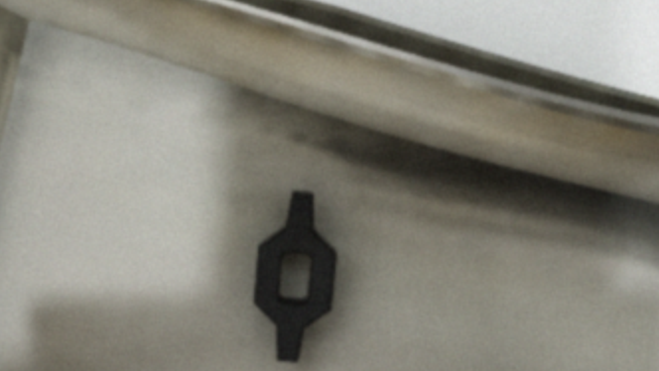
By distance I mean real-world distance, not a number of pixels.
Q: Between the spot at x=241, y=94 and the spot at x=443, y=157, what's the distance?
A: 1.2 in
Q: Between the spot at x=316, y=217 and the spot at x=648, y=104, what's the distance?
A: 2.0 in
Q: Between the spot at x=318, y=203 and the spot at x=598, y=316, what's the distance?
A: 1.7 in
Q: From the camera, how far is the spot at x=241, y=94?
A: 4.6 in
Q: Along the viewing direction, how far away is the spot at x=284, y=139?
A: 4.6 in
